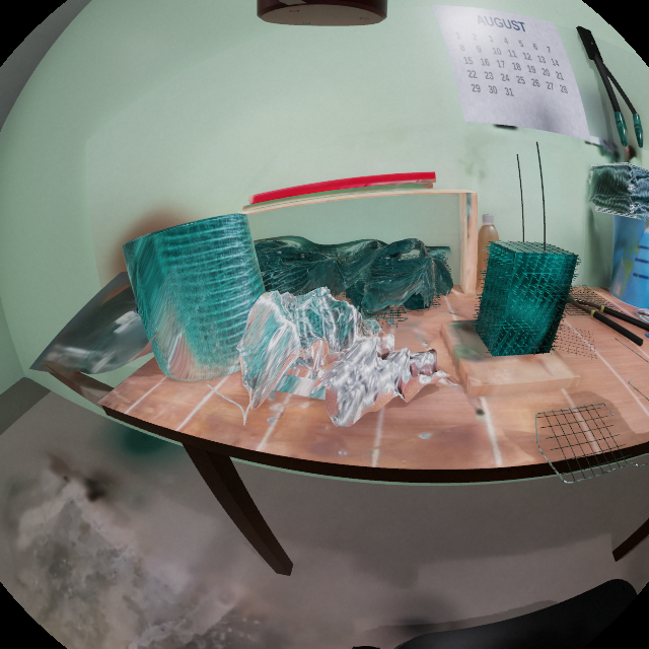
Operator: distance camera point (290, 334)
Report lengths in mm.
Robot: Approximately 326 millimeters
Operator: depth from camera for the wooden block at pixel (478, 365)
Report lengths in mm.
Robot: Approximately 309 millimeters
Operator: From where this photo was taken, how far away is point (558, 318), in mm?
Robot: Approximately 275 millimeters
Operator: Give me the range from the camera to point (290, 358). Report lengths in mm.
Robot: Approximately 313 millimeters
